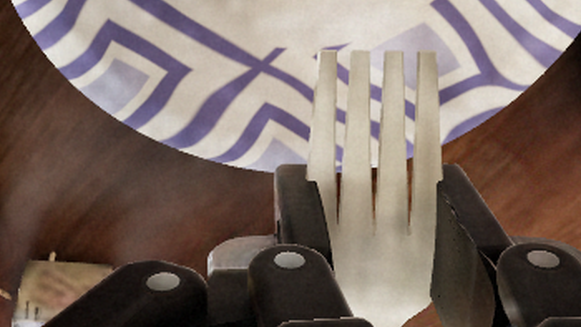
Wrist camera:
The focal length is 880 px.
Depth order question: does the spot at pixel (62,60) come after the beige fork near (389,278) going away from the camera?
A. No
B. Yes
=> B. Yes
Depth order question: does the spot at pixel (427,294) come after the spot at pixel (83,213) going away from the camera?
A. Yes
B. No
=> B. No
Depth order question: does the spot at pixel (291,314) come after the spot at pixel (392,112) going away from the camera?
A. Yes
B. No
=> B. No
